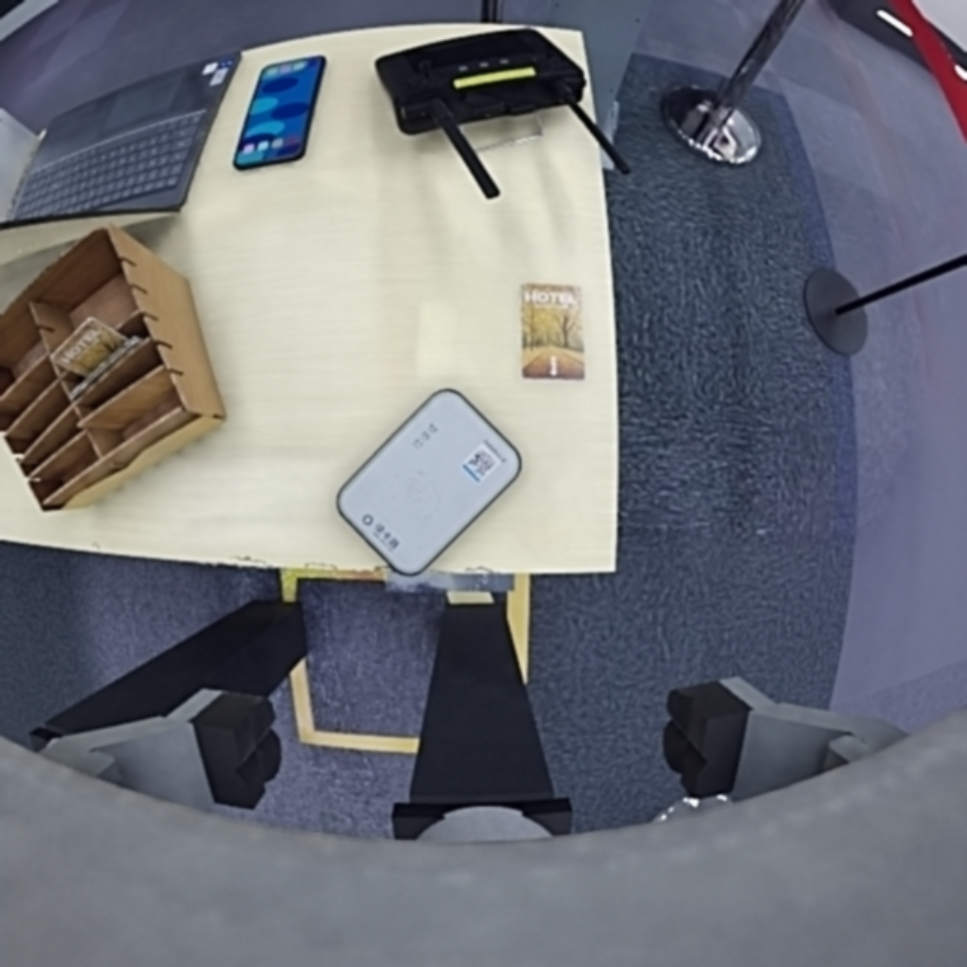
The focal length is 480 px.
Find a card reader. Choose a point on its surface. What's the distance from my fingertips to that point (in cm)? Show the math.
Where the fingertips would meet: at (470, 734), depth ≈ 8.4 cm
Card reader: at (411, 494), depth ≈ 35.8 cm
Ahead = object depth - fingertip depth = 35.8 - 8.4 = 27.4 cm
Right of the fingertips ≈ -5.2 cm
Down from the fingertips ≈ -4.0 cm
Total distance = √(ahead² + right² + down²) = √(27.4² + (-5.2)² + (-4.0)²) = 28.2 cm
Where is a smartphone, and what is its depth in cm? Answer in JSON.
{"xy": [283, 126], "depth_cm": 36.0}
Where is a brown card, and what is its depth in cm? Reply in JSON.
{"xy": [556, 324], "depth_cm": 37.8}
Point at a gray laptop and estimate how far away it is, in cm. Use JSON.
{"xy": [103, 144], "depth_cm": 35.0}
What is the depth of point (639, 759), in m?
1.139
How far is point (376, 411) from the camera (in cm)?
37.8
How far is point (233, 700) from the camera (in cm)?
7.5
